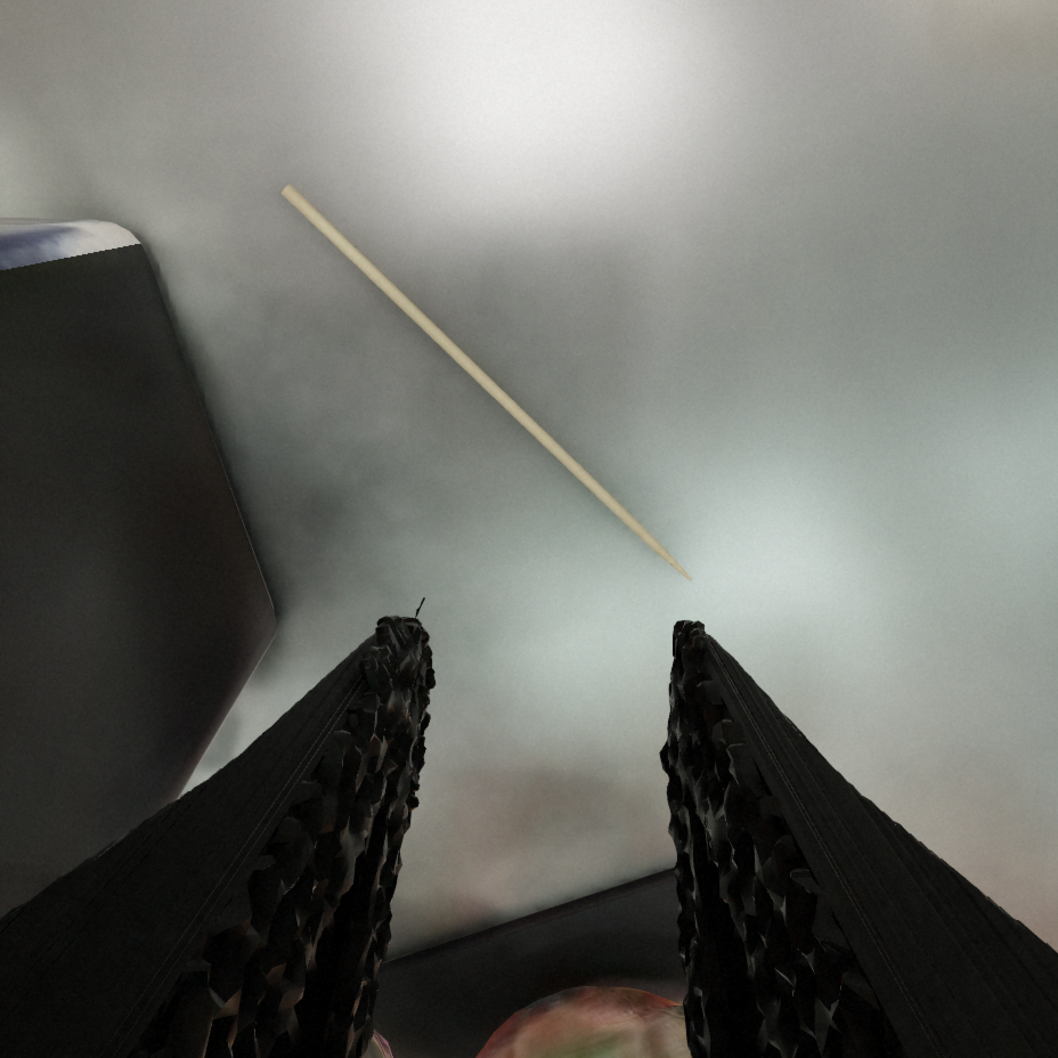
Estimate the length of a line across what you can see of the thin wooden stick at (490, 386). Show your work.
True span ≈ 14.9 cm
Endpoints: (285, 188), (690, 581)
Apparent span = √((690 − 285)² + (581 − 188)²) = 564 px
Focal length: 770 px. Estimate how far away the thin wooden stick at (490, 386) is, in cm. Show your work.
Distance = focal length × true span ÷ apparent span = 770 × 14.9 ÷ 564 = 20.3 cm
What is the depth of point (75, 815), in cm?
13.8
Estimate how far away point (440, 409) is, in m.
0.21
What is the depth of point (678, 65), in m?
0.18
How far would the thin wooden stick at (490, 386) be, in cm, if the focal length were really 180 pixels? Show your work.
Distance = focal length × true span ÷ apparent span = 180 × 14.9 ÷ 564 = 4.8 cm
